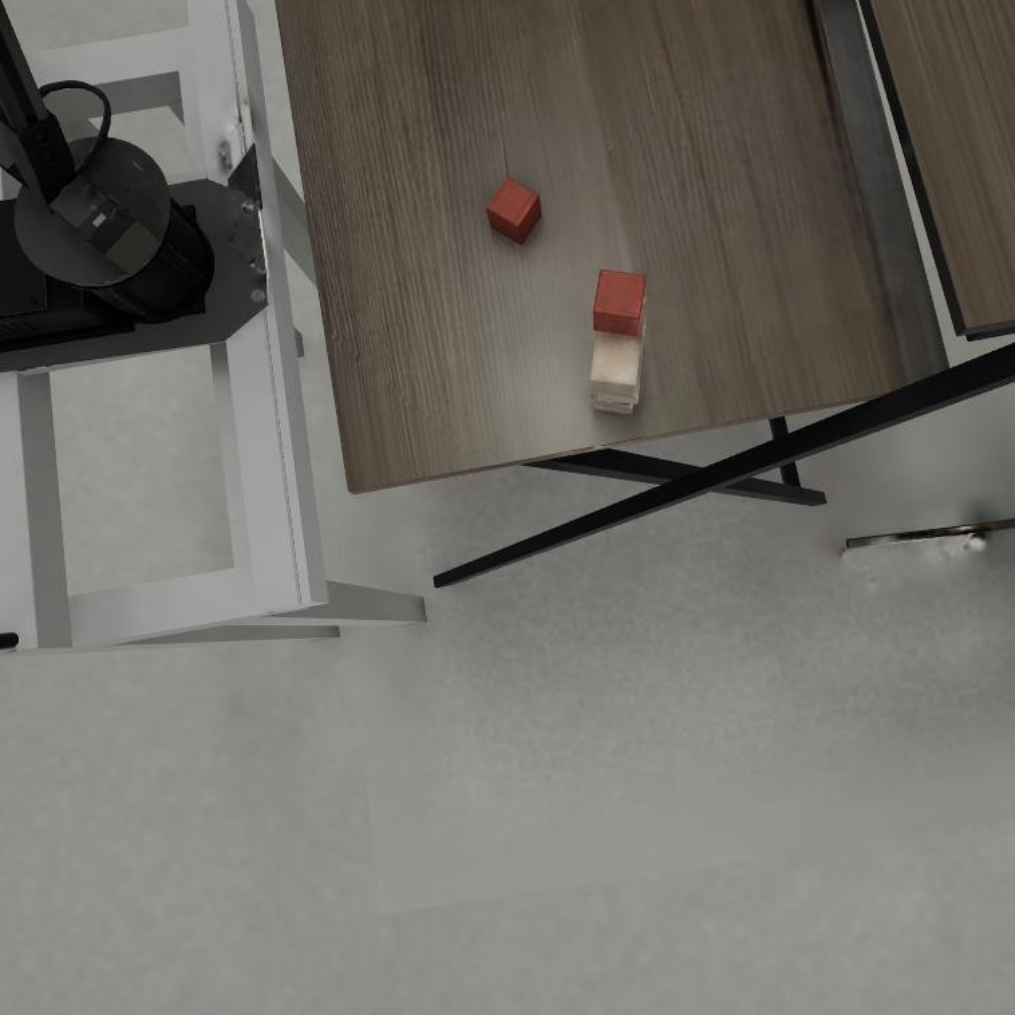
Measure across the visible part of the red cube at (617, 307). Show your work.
True size ≈ 3.9 cm
Edges: (613, 333), (623, 272)
Apparent size = √((623 - 613)² + (333 - 272)²) = 62 px
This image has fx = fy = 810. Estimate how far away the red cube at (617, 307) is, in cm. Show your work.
Depth = focal length × true size / apparent size = 810 × 3.9 / 62 = 51.0 cm
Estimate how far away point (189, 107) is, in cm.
68.9
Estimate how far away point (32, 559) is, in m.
0.600
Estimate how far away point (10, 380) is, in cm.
61.6
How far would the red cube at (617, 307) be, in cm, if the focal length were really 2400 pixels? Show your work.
Depth = focal length × true size / apparent size = 2400 × 3.9 / 62 = 151.0 cm
